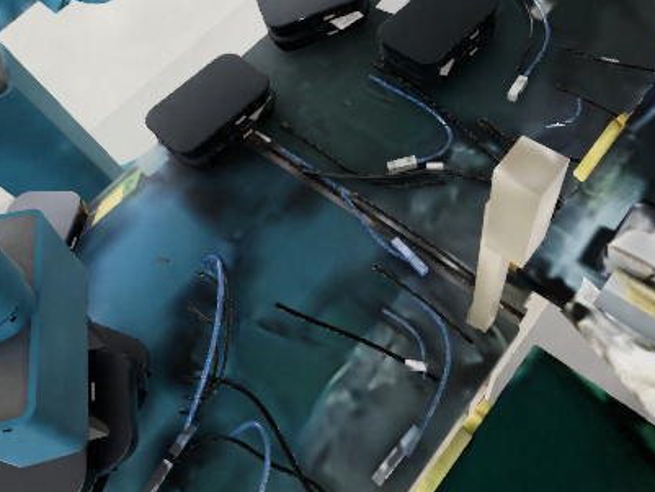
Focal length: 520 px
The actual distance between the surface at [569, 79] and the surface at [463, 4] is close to 0.178 meters.
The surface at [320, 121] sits 0.723 meters from the camera.
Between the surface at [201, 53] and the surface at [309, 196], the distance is 1.558 meters.
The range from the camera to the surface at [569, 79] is 0.668 meters.
